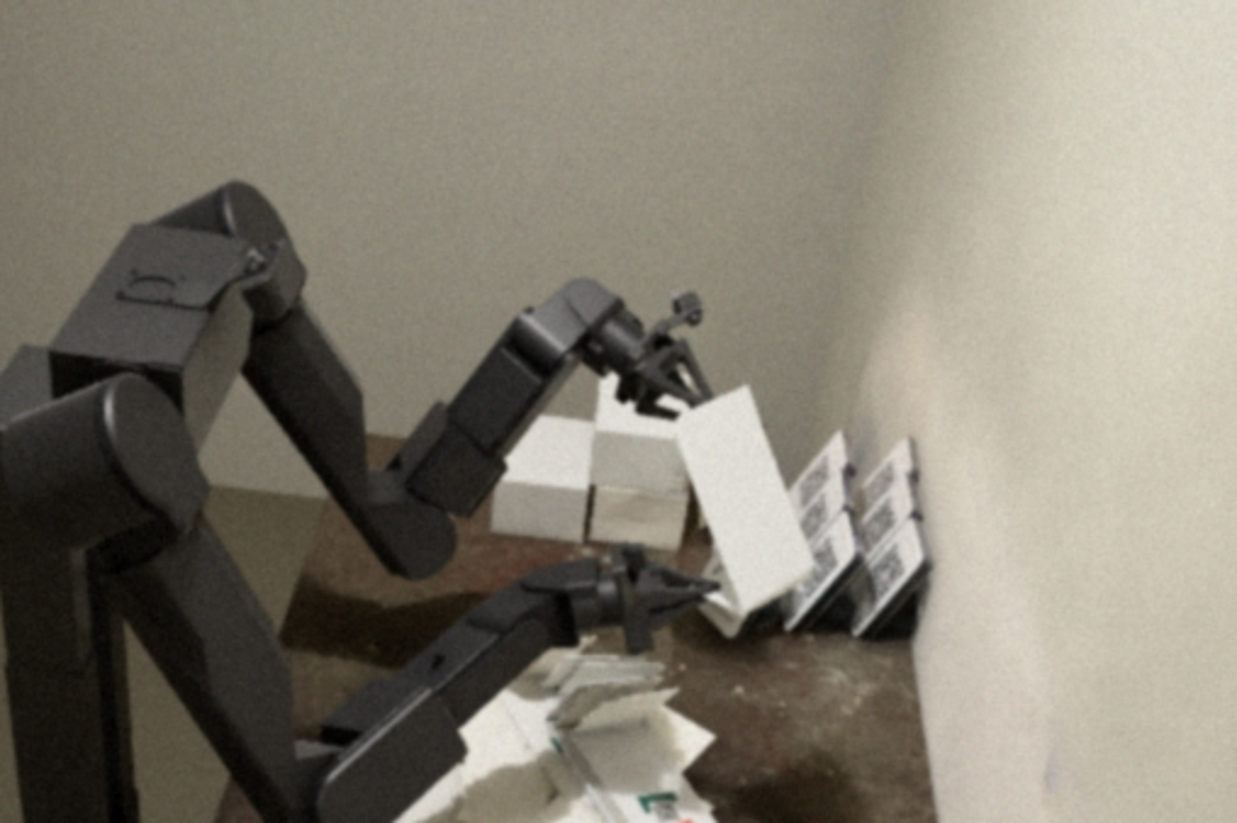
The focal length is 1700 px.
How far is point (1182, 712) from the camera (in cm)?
123.7
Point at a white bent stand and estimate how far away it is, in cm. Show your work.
Location: (770, 551)
Endpoints: (695, 409), (767, 601)
Size in pixels = sqrt((767 - 695)^2 + (601 - 409)^2) = 205 px
Physical size ≈ 20.3 cm
Depth = focal length * physical size / size in pixels = 1700 * 20.3 / 205 = 168.3 cm
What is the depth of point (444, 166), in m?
3.131
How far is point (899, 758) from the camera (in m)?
2.012
